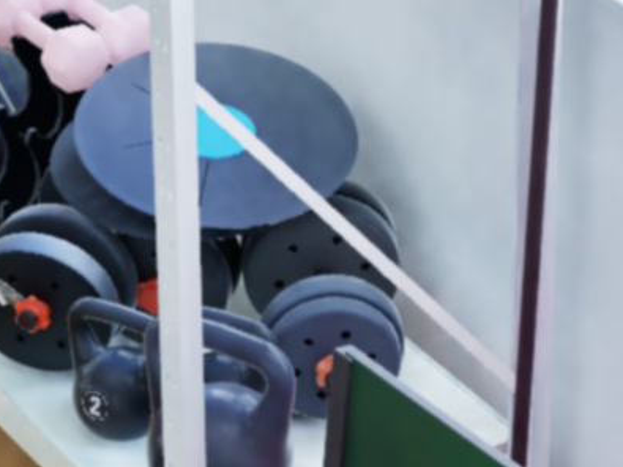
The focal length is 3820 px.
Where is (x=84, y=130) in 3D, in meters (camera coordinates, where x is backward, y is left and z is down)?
(-4.727, 0.281, -0.128)

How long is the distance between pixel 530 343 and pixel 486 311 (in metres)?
0.609

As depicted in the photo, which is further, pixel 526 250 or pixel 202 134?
pixel 202 134

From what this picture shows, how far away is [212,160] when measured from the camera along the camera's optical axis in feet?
15.418

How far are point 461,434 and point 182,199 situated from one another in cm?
54.1

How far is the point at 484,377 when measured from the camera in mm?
4784

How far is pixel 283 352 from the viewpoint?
457.6 cm

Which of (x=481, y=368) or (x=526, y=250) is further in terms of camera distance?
(x=481, y=368)

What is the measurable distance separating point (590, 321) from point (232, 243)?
19.75 inches

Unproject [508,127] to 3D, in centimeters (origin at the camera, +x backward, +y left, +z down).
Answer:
(-457.1, -23.5, -12.7)

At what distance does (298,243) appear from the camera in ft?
15.498

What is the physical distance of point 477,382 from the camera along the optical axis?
4805 mm

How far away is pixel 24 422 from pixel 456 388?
1.749ft

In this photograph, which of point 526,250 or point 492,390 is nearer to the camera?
point 526,250

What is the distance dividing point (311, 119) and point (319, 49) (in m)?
0.188

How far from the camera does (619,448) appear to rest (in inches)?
178.92

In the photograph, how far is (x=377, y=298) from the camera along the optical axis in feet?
15.060

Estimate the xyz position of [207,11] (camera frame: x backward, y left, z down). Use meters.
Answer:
(-5.188, 0.141, -0.300)

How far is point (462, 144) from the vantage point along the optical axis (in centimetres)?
467.7

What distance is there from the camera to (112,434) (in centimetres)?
459.0

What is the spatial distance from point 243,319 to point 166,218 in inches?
16.68
